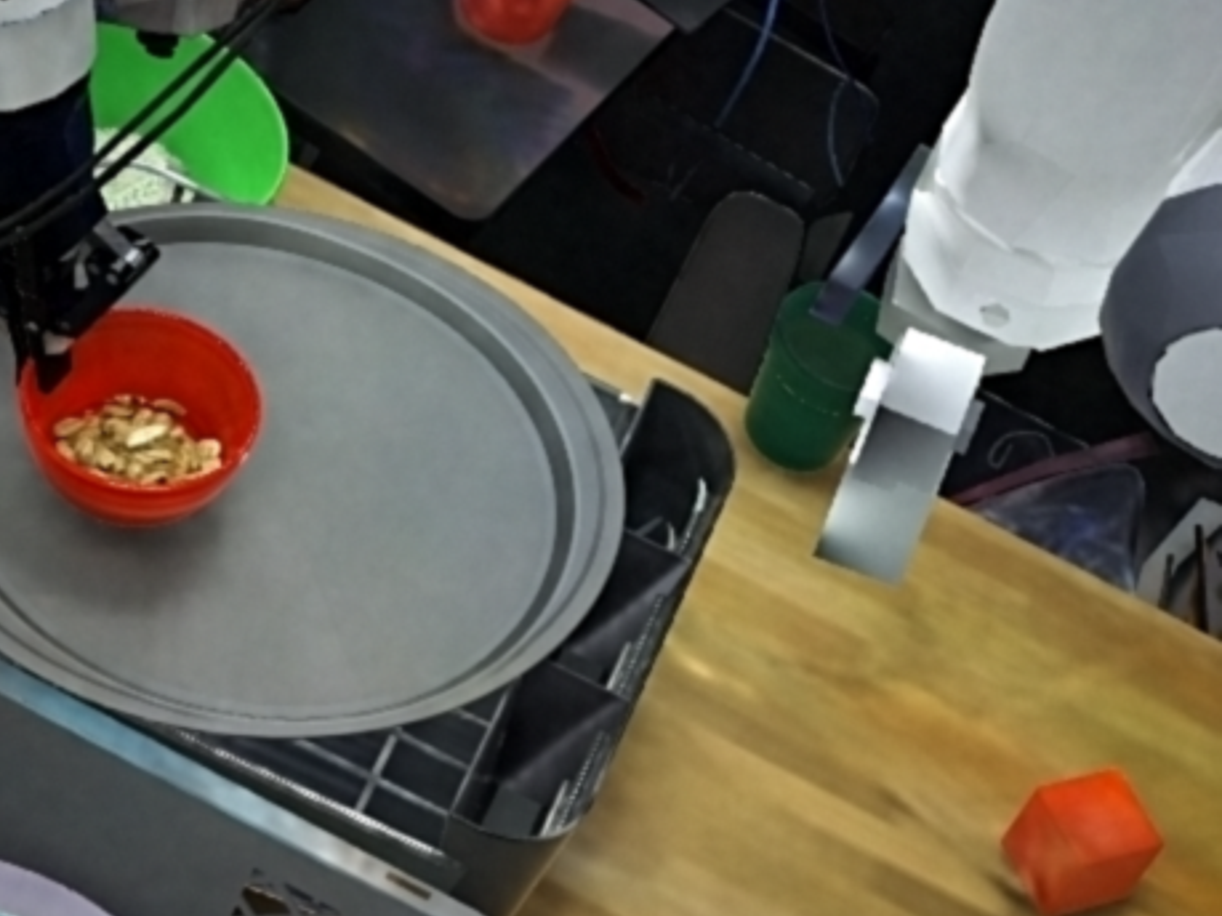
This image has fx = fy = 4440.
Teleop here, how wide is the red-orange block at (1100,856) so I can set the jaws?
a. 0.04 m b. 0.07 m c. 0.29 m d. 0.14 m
b
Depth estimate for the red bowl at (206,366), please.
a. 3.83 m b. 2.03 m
b
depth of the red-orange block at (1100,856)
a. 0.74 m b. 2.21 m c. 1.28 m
b
